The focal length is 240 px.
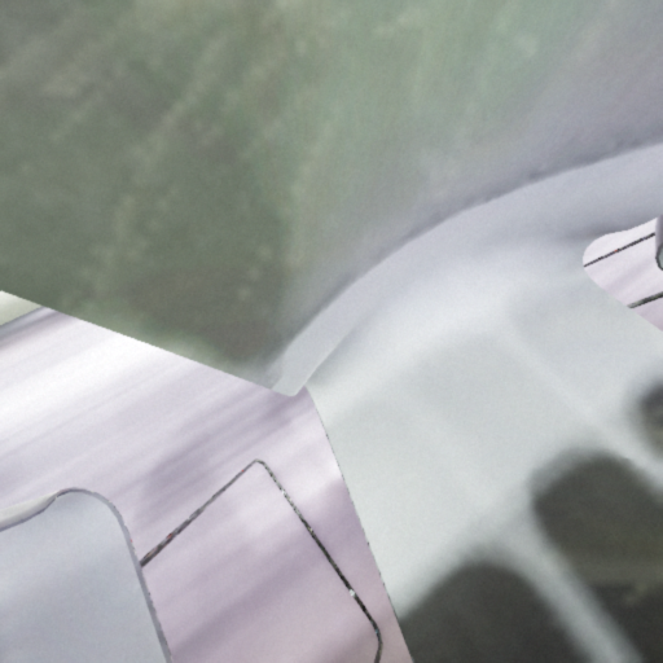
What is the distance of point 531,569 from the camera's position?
20.2 cm

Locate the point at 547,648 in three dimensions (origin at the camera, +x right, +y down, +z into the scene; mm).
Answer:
(165, 242, 180)

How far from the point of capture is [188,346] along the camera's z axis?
0.075 meters

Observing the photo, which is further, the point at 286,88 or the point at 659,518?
the point at 659,518

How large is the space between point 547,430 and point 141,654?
1.393 feet

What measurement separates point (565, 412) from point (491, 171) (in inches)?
10.36

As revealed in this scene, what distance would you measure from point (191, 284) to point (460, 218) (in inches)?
9.43

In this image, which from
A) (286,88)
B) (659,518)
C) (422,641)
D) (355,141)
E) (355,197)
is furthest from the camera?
(659,518)

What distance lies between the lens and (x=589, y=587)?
0.640 feet

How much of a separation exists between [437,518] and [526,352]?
221 mm

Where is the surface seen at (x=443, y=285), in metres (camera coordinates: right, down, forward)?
(0.146, -0.060, 0.306)

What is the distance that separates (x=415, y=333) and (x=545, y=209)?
0.185 m

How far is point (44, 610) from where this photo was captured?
0.720 feet

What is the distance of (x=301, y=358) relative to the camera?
165 millimetres

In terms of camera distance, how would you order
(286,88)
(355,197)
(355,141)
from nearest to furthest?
(286,88), (355,141), (355,197)

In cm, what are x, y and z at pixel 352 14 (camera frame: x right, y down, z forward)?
(0.6, -8.8, 6.5)

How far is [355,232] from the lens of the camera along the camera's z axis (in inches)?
5.26

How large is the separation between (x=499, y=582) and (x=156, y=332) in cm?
31.5

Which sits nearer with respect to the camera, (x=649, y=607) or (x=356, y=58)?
(x=356, y=58)

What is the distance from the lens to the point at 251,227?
0.075 metres

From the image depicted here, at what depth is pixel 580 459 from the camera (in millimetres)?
238

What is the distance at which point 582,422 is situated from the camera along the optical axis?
0.830 ft

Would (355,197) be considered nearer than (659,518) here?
Yes
